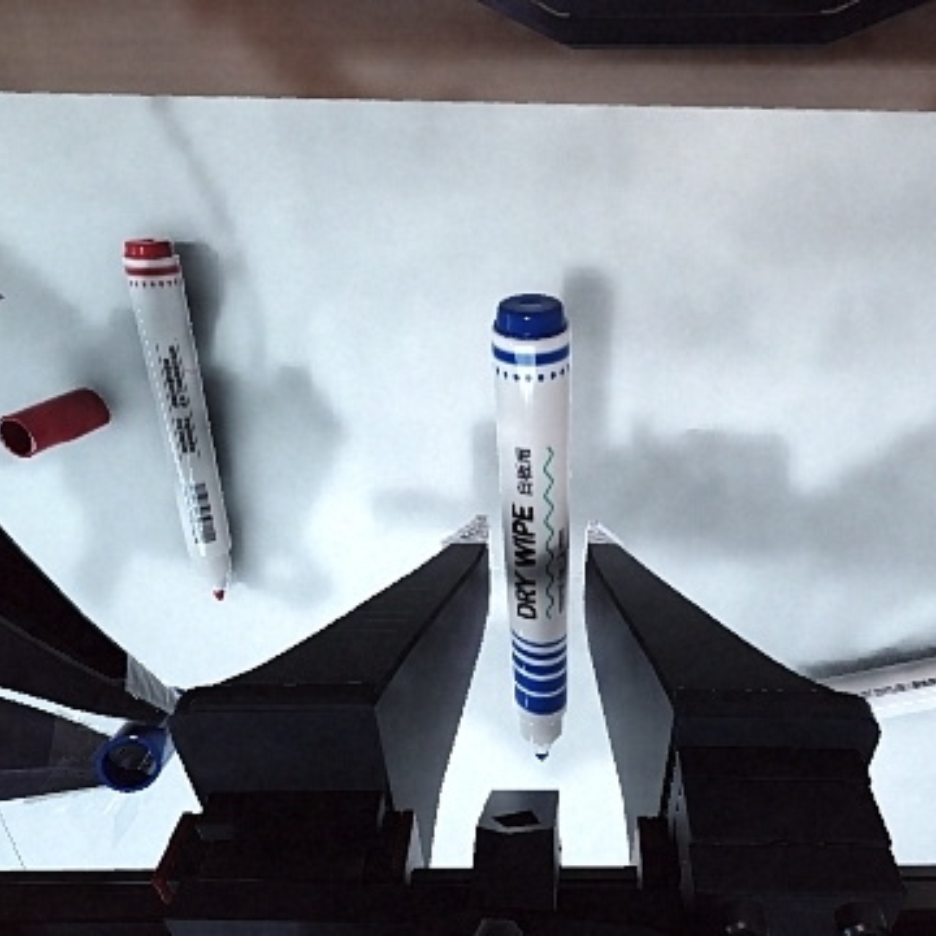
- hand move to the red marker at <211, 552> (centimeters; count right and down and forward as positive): -12.3, 6.0, 7.1
